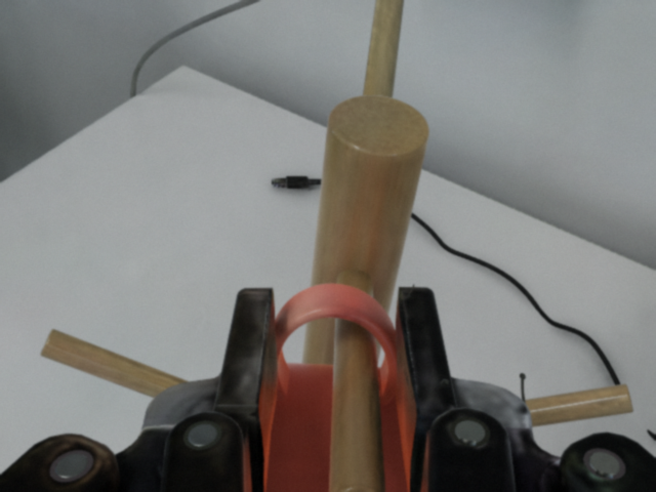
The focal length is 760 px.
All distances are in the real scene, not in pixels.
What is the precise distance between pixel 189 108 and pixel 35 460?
67.9 centimetres

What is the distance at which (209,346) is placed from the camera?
55.0cm

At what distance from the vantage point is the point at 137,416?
503 millimetres

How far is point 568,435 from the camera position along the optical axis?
524 millimetres

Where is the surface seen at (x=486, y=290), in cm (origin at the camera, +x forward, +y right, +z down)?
(61.5, 12.9, 3.6)

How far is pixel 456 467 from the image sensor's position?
0.347ft

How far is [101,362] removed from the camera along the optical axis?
0.758 feet

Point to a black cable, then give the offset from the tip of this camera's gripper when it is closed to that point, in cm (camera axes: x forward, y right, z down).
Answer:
(562, 327), offset (43.2, 18.1, 4.7)

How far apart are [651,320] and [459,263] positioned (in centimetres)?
15.9

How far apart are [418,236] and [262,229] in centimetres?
13.5

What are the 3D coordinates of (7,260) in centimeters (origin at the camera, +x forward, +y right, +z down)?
(59.1, -25.0, 1.2)

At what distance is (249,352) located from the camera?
0.431ft

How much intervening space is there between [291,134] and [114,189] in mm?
181

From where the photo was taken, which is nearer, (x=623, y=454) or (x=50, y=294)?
(x=623, y=454)

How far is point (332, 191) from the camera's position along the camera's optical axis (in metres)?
0.17

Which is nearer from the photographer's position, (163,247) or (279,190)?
(163,247)

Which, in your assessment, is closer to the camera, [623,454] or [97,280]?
[623,454]

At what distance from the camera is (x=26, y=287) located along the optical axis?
57.3cm
